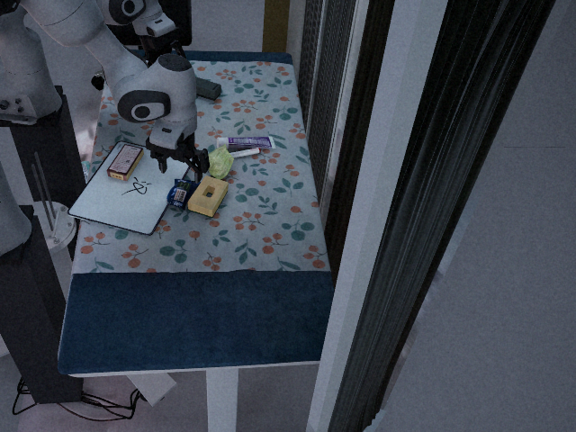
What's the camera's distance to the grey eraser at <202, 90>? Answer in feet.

6.1 feet.

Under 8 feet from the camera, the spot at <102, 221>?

Yep.

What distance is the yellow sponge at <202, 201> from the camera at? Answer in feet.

5.1 feet.

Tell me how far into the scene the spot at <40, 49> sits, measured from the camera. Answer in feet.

5.3 feet.

